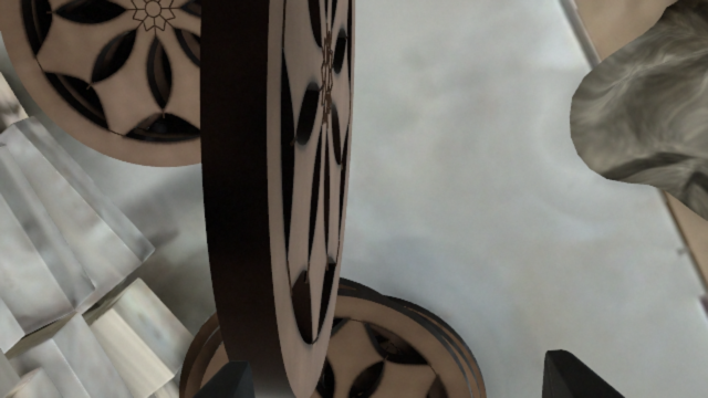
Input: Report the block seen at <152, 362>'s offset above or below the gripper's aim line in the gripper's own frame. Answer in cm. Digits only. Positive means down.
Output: 19.5
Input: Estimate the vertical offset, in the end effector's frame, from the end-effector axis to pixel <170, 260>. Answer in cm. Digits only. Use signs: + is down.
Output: 18.6
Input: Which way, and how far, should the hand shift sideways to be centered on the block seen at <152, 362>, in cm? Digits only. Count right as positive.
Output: -10.7
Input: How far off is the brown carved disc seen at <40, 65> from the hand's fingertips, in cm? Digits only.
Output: 29.7
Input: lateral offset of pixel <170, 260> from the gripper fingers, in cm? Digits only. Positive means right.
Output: -11.2
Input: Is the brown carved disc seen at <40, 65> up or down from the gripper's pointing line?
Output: down
